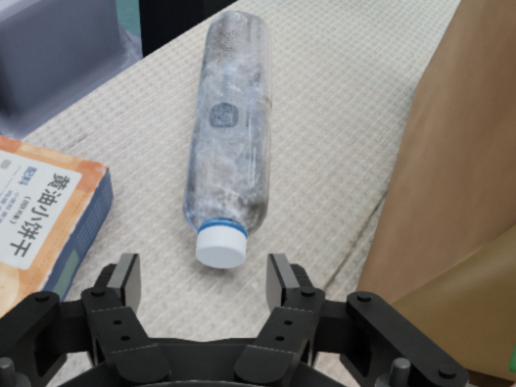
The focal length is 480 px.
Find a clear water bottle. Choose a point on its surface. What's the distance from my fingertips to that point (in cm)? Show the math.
Where the fingertips would meet: pixel (203, 277), depth ≈ 19.7 cm
Clear water bottle: pixel (236, 155), depth ≈ 32.0 cm
Forward = object depth - fingertip depth = 32.0 - 19.7 = 12.3 cm
Right of the fingertips ≈ 2.2 cm
Down from the fingertips ≈ -4.7 cm
Straight-line distance = sqrt(forward^2 + right^2 + down^2) = sqrt(12.3^2 + 2.2^2 + (-4.7)^2) = 13.3 cm
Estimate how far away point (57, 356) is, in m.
0.15
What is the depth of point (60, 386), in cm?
10.5
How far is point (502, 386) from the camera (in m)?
0.26
